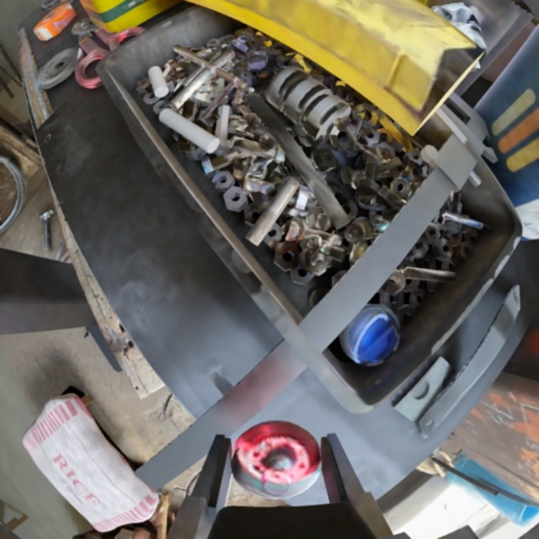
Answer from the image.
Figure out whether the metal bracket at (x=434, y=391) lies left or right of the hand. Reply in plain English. Aligning the TCP with the metal bracket at (x=434, y=391) requires a shift to the right.
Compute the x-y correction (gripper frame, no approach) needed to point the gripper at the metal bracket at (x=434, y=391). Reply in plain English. To center the metal bracket at (x=434, y=391) on the tool axis, the gripper moves 0.135 m right and 0.021 m down.
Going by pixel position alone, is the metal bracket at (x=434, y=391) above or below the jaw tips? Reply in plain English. In the image, the metal bracket at (x=434, y=391) is above the jaw tips.
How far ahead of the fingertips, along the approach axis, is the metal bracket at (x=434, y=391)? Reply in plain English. Depth-wise, along the approach, the metal bracket at (x=434, y=391) lies in front of the fingers by 0.072 m.
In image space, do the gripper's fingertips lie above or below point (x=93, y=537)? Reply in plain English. The gripper's fingertips appear above point (x=93, y=537) in the picture.
